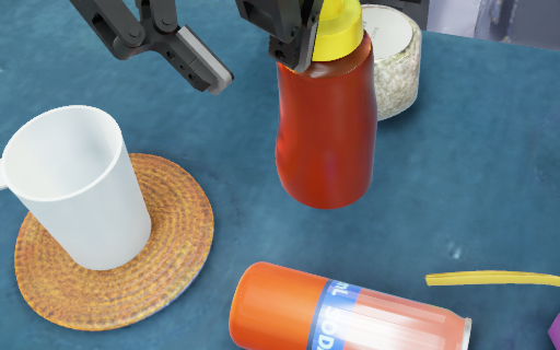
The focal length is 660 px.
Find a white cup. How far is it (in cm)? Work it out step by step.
Pixel: (113, 217)
Edge pixels: (25, 123), (147, 240)
Apparent size = sqrt((147 - 25)^2 + (240 - 123)^2) = 169 px
Real size ≈ 12.1 cm
Depth = focal length * real size / apparent size = 660 * 12.1 / 169 = 47.3 cm
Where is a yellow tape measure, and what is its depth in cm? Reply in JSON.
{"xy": [503, 276], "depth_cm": 40.0}
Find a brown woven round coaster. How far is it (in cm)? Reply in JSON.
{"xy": [53, 280], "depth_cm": 49.0}
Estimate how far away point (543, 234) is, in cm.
47.8
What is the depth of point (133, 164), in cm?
54.9
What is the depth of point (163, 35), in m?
0.34
